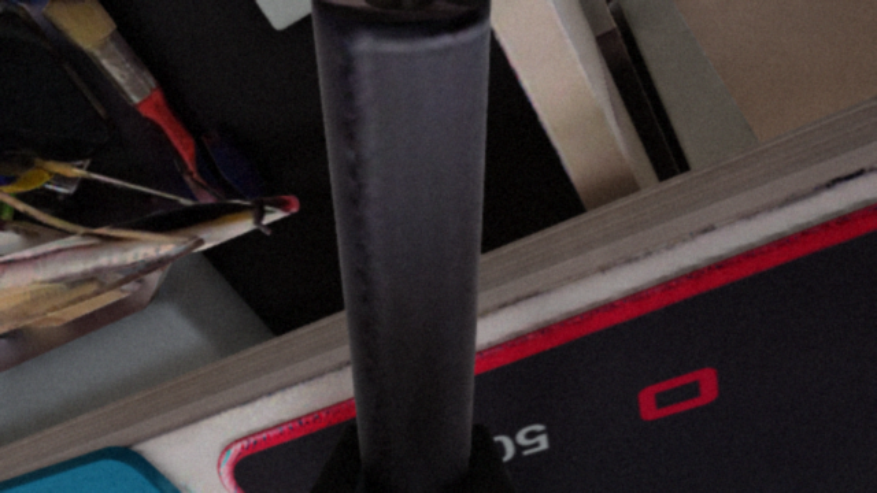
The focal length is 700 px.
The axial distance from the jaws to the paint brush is 20.2 centimeters.
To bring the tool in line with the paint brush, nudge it left.
